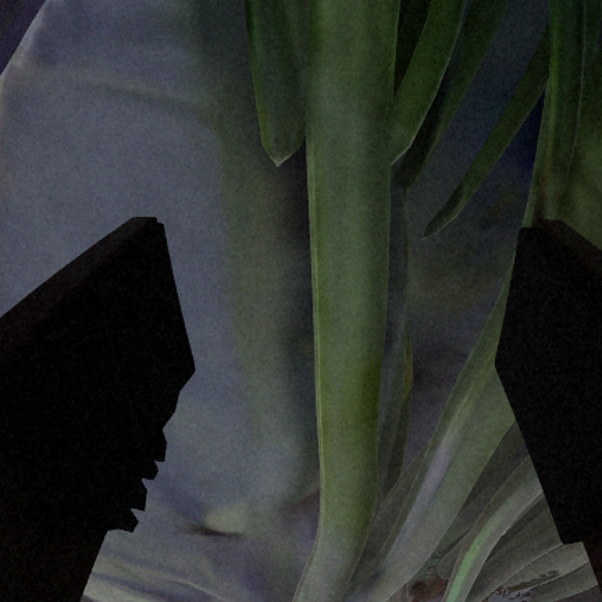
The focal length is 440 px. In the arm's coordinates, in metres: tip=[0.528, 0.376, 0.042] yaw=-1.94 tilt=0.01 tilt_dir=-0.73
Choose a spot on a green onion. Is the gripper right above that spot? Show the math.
Green onion: pixel (319, 18)
Spot straight below the gripper: (348, 190)
Offset right in the image: about -0.009 m
Offset up in the image: about 0.048 m
Image right, in the arm's axes = (cos(yaw), sin(yaw)) = (cos(-1.94), sin(-1.94)) = (-0.361, -0.933)
Image up, in the arm's axes = (-sin(yaw), cos(yaw)) = (0.933, -0.361)
Move = offset right * image right + offset up * image up = -0.009 * (-0.361, -0.933) + 0.048 * (0.933, -0.361) = (0.048, -0.009) m
Target = tip + move = (0.528, 0.376) + (0.048, -0.009) = (0.576, 0.367) m
Length of the move = sqrt(0.048^2 + (-0.009)^2) = 0.049 m
Lined up (within 0.02 m)? 0.049 >= 0.02, so no
